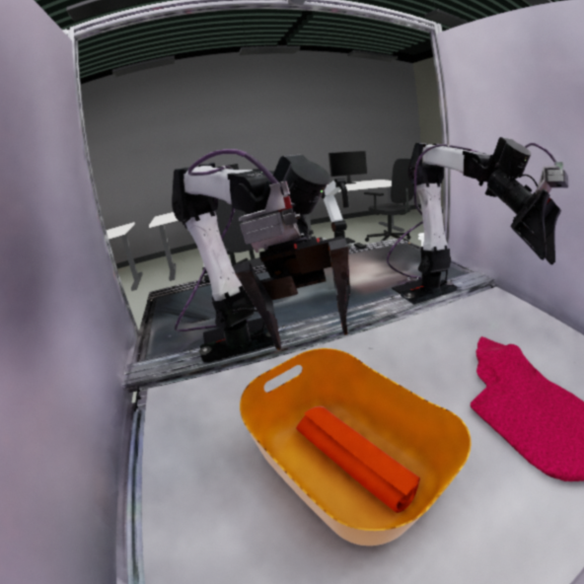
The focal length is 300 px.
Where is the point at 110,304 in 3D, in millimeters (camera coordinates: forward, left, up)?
(728, 493, -31)

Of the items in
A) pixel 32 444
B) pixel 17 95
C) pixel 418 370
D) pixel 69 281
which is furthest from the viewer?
pixel 418 370

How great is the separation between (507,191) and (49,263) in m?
0.88

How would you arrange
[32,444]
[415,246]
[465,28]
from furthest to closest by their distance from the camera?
1. [415,246]
2. [465,28]
3. [32,444]

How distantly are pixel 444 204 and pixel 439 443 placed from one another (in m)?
1.03

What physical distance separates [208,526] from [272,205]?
0.44m

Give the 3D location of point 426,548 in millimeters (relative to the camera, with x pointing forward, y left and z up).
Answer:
(269, -179, -334)

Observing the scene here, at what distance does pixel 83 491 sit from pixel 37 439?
0.411 ft

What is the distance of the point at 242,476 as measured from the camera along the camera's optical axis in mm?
419

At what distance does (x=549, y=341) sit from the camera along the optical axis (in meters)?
0.59

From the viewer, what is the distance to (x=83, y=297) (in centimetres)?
55.6

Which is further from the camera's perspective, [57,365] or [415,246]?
[415,246]

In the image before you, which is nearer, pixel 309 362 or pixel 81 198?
pixel 309 362

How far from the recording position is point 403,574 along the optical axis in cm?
24.4

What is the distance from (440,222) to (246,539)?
0.87 m

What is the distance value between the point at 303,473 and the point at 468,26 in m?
1.36

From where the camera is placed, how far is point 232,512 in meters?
0.36

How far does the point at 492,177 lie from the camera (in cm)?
50.4

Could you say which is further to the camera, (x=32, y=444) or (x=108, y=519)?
(x=108, y=519)

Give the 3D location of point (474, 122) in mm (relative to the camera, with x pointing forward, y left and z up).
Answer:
(829, -645, 601)

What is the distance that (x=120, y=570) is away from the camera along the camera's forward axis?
28.2 centimetres

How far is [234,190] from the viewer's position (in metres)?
0.46

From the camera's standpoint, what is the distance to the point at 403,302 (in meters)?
0.87
